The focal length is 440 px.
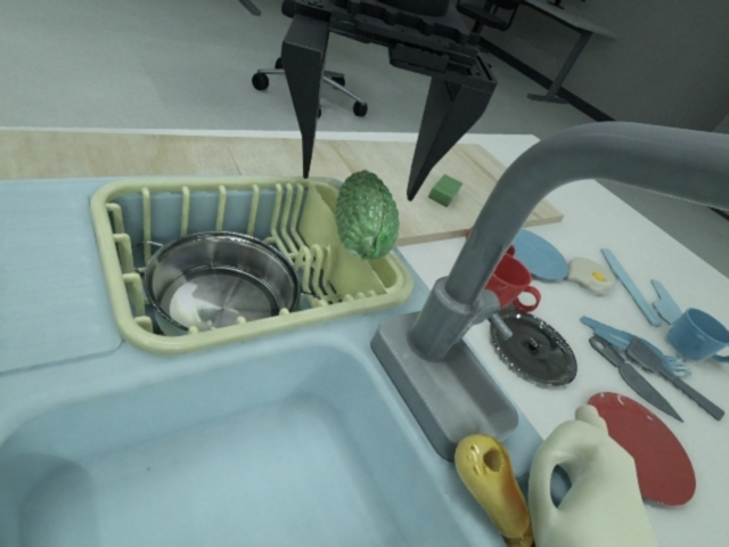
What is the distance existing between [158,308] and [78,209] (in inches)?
3.02

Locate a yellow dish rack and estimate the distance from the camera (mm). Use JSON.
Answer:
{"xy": [360, 296], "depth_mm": 283}

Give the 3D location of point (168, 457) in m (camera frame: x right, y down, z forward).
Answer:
(-0.106, 0.099, 0.238)

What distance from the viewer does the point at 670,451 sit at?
0.408 m

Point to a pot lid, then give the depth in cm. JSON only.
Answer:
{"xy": [527, 349], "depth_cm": 45.3}

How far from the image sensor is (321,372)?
270 millimetres

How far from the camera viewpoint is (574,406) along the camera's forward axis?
1.374 feet

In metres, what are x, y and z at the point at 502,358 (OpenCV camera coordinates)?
(0.137, 0.084, 0.436)

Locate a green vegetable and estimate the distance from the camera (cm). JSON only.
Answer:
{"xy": [368, 220], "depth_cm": 27.8}

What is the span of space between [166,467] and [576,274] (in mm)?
528

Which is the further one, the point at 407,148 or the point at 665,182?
the point at 407,148

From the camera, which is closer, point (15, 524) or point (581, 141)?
point (581, 141)

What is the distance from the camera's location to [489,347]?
1.449 feet

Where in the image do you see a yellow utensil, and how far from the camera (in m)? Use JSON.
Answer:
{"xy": [484, 483], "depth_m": 0.194}

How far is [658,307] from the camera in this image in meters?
0.604

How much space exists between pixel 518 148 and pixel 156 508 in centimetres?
89.1

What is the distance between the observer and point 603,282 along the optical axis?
1.927 feet

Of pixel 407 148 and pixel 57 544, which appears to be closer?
pixel 57 544

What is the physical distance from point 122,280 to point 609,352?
1.592 ft

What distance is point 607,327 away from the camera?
1.733ft

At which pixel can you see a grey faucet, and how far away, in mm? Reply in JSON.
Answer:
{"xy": [458, 413], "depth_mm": 224}

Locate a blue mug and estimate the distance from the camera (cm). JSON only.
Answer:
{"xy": [693, 341], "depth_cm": 52.2}

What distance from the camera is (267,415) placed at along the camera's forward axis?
271 millimetres
